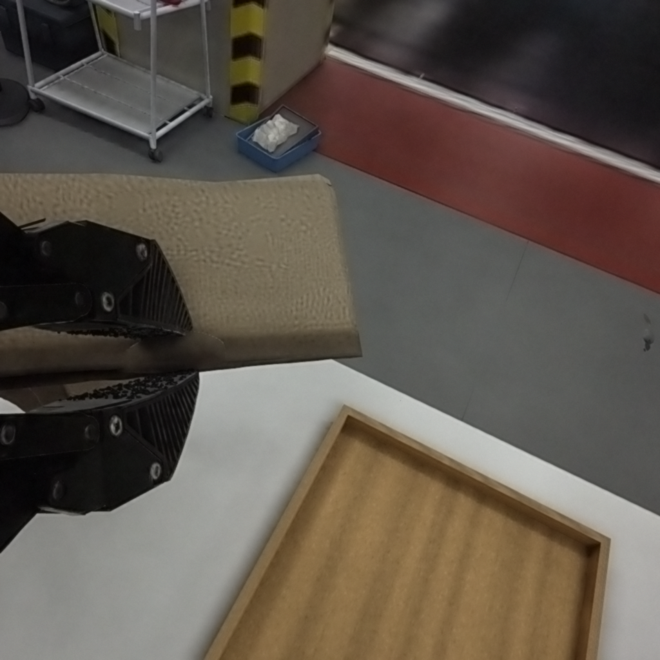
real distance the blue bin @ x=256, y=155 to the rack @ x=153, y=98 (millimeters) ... 413
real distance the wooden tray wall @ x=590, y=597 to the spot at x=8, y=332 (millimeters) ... 465
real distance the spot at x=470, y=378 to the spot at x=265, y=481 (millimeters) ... 1221
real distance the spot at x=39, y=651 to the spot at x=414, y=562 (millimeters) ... 282
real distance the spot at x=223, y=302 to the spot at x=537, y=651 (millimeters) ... 387
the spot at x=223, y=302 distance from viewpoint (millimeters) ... 219
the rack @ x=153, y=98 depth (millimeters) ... 1835
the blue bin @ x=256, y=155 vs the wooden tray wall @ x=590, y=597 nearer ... wooden tray wall
